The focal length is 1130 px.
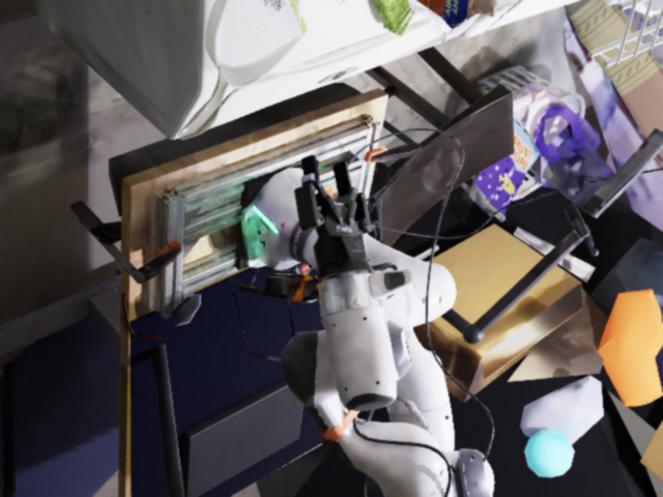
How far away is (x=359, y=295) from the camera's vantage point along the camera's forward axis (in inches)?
59.67

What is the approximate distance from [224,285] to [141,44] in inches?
24.02

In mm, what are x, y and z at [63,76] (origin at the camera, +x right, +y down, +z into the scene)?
(-644, -415, 2714)

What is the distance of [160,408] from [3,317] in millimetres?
1113

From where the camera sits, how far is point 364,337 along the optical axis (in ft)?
4.940

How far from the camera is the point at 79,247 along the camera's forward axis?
3.091m

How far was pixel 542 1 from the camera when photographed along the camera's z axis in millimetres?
2278

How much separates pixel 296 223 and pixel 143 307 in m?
0.351

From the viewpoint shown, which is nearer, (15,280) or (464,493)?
(464,493)

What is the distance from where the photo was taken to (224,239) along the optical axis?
86.91 inches

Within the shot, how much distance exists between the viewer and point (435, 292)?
197.6 cm

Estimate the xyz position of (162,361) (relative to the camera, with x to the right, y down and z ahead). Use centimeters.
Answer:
(-33.2, 22.2, 221.3)

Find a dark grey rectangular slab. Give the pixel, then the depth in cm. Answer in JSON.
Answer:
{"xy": [207, 462], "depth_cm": 260.1}

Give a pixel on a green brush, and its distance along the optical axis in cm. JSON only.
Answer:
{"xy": [397, 16], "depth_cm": 188.6}

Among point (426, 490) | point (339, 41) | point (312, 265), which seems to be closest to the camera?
point (426, 490)

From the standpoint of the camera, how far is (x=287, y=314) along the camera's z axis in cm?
250.5

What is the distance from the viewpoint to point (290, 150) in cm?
215.5

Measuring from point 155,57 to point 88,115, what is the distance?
1.066 m

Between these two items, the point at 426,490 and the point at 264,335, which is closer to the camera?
the point at 426,490
